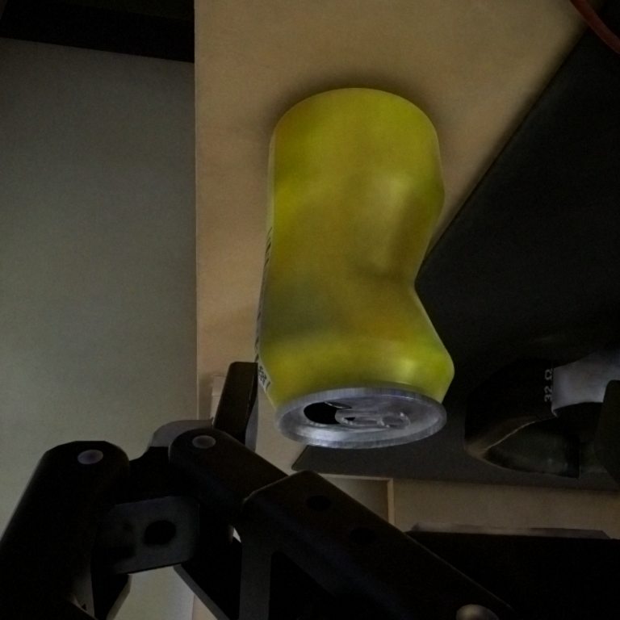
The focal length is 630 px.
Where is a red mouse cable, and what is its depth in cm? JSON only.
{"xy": [584, 4], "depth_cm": 19.5}
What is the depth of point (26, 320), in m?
0.788
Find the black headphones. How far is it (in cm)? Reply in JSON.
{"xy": [507, 409], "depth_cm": 38.0}
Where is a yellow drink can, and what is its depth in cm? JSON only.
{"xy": [345, 267], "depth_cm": 19.4}
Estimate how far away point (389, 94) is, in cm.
22.5
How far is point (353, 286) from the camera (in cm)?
19.1
